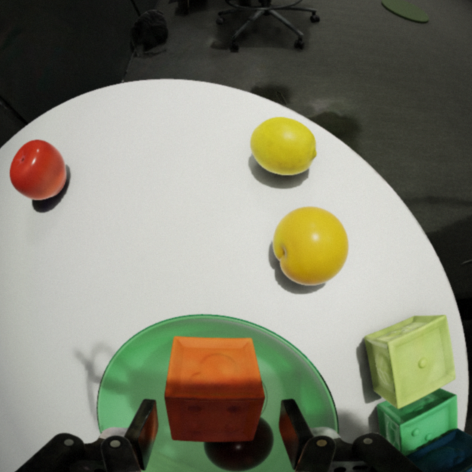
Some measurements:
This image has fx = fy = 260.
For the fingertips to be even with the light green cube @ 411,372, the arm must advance 0.5 cm.
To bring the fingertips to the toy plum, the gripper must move 1.3 cm right, 5.1 cm down and 0.9 cm forward.
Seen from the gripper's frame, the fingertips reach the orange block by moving 1.3 cm left, 1.1 cm up and 0.5 cm forward.
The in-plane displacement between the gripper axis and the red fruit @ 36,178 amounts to 21.2 cm left and 16.7 cm up.
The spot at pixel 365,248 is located 17.8 cm from the end effector's fingertips.
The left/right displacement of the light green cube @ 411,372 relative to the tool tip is 13.4 cm right.
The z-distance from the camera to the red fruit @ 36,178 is 25.6 cm.
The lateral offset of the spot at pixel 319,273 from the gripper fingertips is 7.1 cm right.
